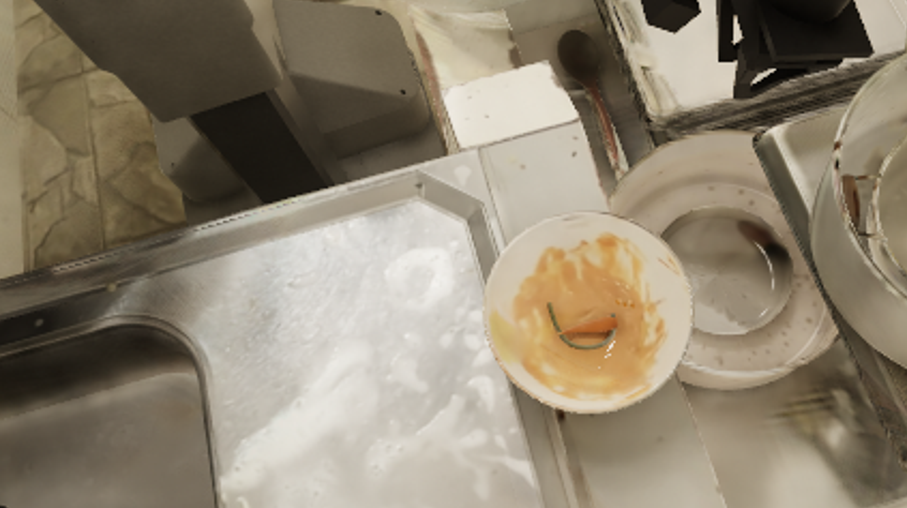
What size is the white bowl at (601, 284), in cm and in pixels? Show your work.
True span ≈ 17.1 cm
Edge pixels: (482, 311), (694, 311)
Span in pixels = 694 - 482 = 212 px
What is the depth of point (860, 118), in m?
0.91
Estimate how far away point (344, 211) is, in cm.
81.3
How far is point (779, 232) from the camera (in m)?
1.22
